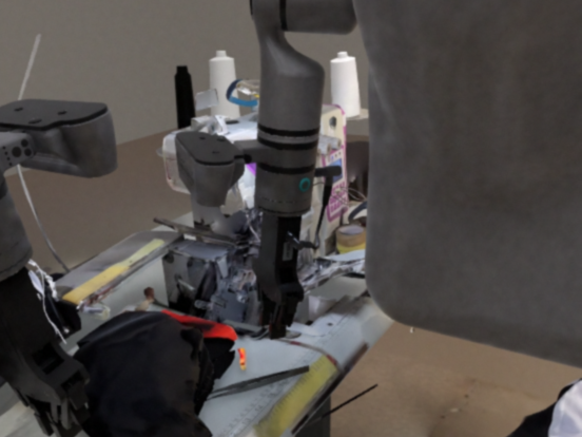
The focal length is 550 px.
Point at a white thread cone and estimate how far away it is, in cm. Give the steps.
Position in the image: (350, 95)
Edge pixels: (331, 85), (358, 83)
Size in pixels = sqrt((358 - 331)**2 + (85 - 83)**2) = 27 px
True size ~ 5.3 cm
Distance from the camera = focal length * true size / size in pixels = 550 * 5.3 / 27 = 108.0 cm
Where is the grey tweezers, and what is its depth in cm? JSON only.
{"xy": [251, 384], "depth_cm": 63.5}
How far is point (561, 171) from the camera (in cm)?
27.6
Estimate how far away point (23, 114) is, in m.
0.354
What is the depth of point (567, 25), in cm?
20.8
